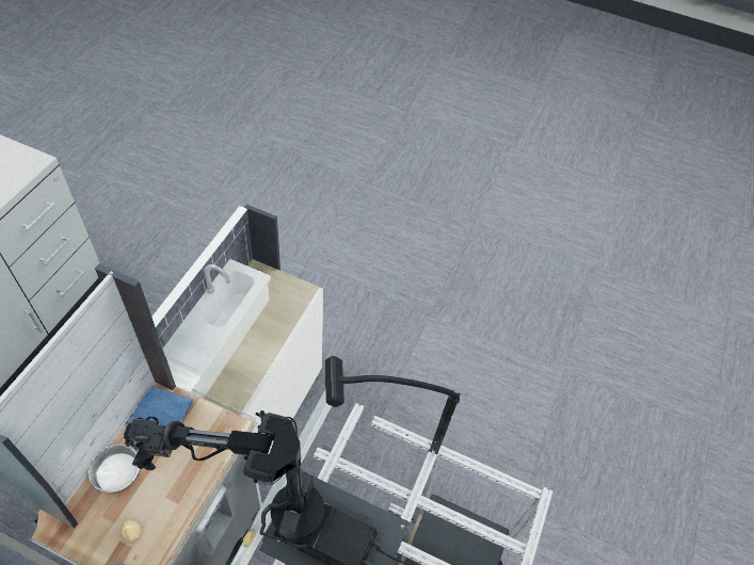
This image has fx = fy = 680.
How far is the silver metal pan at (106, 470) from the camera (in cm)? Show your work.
True size ≈ 10.6 cm
Opposite edges: (114, 444), (114, 494)
Apparent size = 494 - 444 = 50 px
Distance = focal length · true size / apparent size = 680 · 10.6 / 50 = 144.2 cm
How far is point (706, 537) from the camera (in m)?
2.02
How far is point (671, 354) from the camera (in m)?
2.40
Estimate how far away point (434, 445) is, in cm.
147.2
